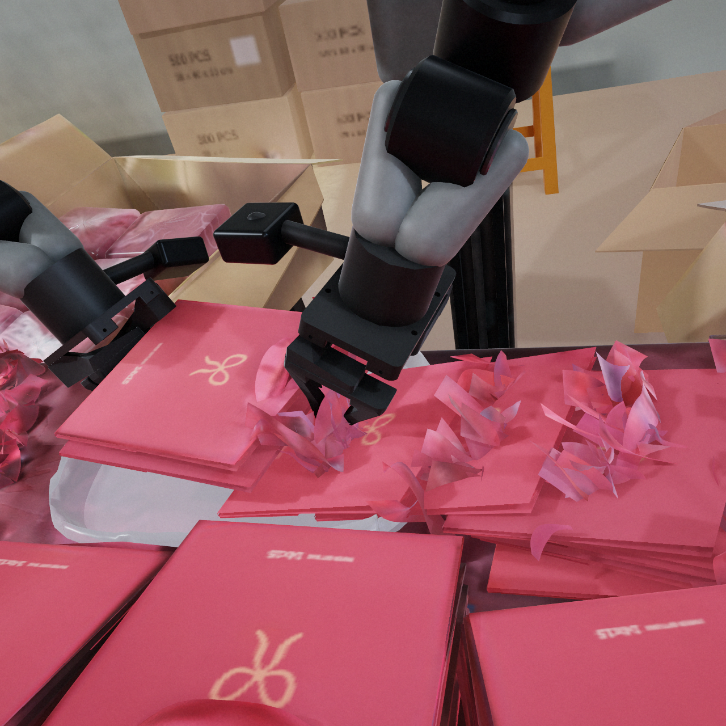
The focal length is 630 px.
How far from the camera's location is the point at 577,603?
27.0cm

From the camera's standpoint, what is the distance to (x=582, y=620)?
262mm

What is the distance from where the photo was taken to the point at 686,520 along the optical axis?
0.304m

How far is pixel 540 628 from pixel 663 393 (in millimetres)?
182

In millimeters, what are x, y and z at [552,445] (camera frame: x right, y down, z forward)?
(106, 46, 353)

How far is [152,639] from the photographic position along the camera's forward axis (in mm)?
267

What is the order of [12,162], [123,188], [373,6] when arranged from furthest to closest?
1. [123,188]
2. [12,162]
3. [373,6]

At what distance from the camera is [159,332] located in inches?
18.10

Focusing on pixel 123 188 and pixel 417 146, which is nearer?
pixel 417 146

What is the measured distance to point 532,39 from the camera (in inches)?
11.80

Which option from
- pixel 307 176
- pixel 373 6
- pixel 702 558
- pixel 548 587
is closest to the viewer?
pixel 702 558

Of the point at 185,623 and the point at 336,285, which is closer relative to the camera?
the point at 185,623

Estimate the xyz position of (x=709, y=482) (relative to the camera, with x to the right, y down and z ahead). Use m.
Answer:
(0.175, 0.061, 0.317)

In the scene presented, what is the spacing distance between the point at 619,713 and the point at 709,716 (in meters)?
0.029

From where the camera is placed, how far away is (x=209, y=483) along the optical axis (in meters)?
0.387

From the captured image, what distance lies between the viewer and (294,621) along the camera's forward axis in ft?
0.878

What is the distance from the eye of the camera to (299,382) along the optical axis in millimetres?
387

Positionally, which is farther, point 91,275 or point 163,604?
point 91,275

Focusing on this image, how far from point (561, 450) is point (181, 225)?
79.4 centimetres

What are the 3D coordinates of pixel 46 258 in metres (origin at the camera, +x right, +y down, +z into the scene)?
(-0.219, -0.072, 0.435)

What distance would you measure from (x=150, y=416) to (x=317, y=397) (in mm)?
107

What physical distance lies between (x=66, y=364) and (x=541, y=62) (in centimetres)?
37.5

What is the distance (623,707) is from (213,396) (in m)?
0.281
